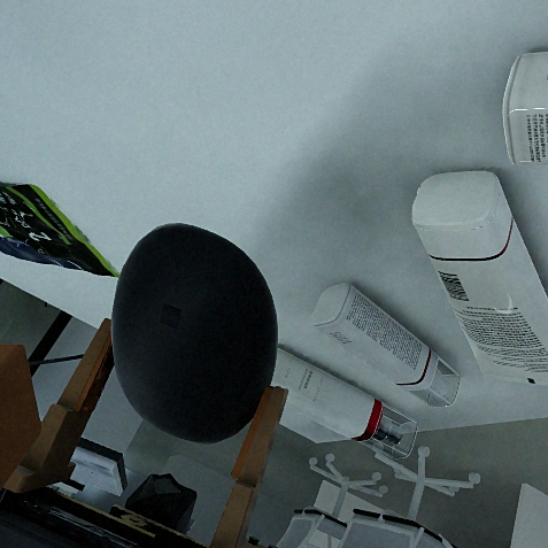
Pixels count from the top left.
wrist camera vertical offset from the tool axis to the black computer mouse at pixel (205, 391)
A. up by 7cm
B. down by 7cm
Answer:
B
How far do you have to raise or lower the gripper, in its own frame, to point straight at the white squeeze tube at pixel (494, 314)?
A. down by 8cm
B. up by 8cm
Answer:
A
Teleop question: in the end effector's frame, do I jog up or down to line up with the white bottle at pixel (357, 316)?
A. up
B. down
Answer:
B
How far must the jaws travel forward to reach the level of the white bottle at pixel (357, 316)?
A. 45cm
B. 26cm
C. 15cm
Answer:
B
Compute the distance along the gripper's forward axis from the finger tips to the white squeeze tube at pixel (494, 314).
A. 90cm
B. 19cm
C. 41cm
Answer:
B
